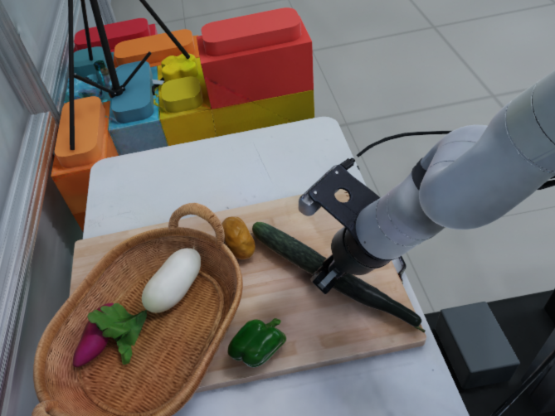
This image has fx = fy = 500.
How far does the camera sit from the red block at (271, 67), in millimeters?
1371 mm.
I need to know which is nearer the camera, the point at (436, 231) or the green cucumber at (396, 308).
the point at (436, 231)
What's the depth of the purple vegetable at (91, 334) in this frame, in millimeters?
I'd estimate 768 mm.
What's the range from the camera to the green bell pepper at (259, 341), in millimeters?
Approximately 722 mm.
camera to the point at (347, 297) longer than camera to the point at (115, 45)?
No.
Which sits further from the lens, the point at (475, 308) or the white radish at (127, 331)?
It would be the point at (475, 308).
